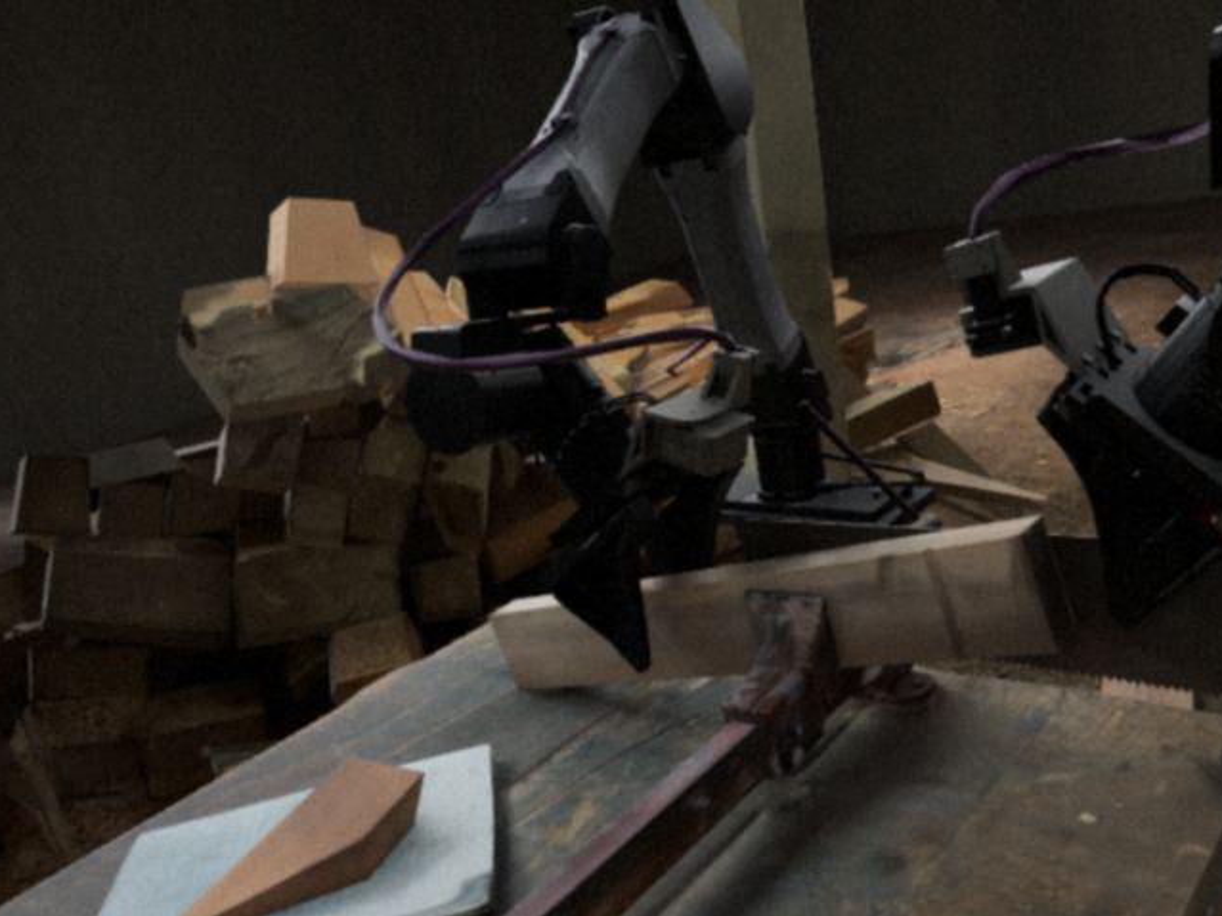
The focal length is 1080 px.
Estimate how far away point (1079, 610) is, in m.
0.54
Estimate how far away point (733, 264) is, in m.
0.87
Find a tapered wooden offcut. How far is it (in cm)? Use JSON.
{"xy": [343, 838], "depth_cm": 60.5}
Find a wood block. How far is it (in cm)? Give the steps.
Location: (303, 226)
Edge pixels: (269, 243), (366, 247)
Span in the image = sqrt((366 - 269)**2 + (247 - 243)**2) = 97 px
Actual span ~ 10.3 cm
Distance from the camera = focal length * actual span / span in the image = 1080 * 10.3 / 97 = 114.7 cm
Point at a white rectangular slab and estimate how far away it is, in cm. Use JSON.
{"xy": [458, 846], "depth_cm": 61.9}
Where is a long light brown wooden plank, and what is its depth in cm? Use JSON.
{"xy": [880, 605], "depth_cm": 57.7}
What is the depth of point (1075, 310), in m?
0.48
